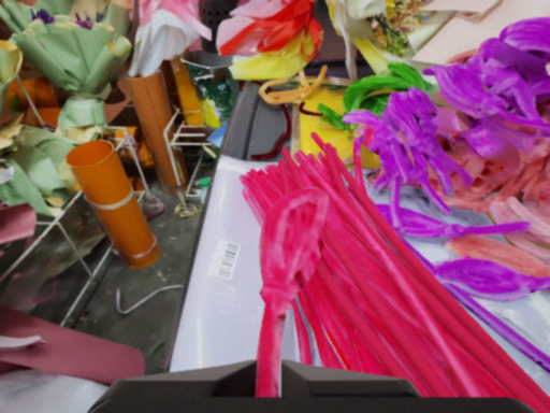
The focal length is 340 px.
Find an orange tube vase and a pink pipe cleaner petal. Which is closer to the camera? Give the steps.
Orange tube vase: pixel (103, 189), depth ~ 75.6 cm
Pink pipe cleaner petal: pixel (287, 236), depth ~ 17.4 cm
Depths: 17.4 < 75.6
Closer: pink pipe cleaner petal
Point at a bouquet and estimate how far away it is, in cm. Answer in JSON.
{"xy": [265, 44], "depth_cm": 64.8}
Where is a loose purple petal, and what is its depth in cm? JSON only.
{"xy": [481, 271], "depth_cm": 25.7}
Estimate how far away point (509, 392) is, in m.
0.167
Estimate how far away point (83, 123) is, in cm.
93.5
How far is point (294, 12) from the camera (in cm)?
63.3
